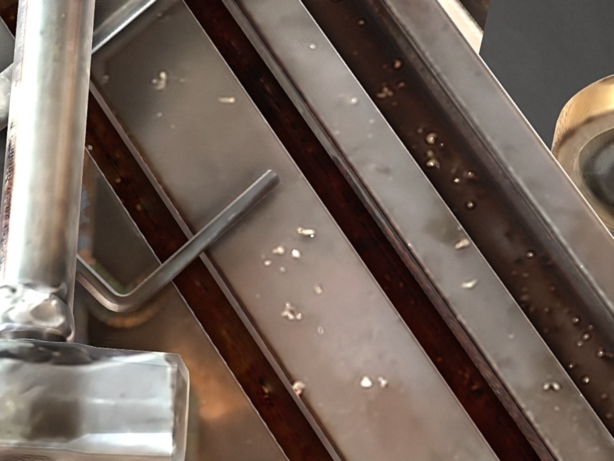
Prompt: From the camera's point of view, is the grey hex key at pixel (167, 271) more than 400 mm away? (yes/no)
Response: yes

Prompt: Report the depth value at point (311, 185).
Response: 706 mm

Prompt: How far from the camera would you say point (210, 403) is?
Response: 650 mm

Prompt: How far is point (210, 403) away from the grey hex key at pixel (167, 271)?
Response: 43 mm

